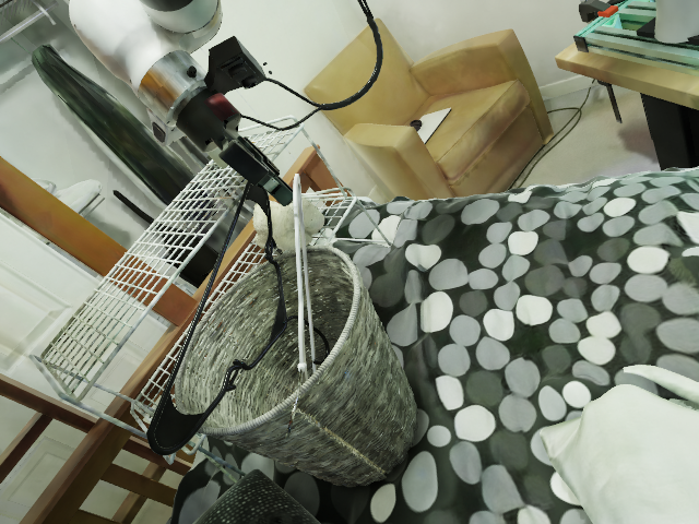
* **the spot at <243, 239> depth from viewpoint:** 110.3cm
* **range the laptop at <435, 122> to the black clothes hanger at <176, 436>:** 197.1cm
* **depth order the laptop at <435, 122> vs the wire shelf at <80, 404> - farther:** the laptop
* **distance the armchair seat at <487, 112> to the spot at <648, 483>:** 173.0cm
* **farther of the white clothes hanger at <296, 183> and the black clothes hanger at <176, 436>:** the white clothes hanger
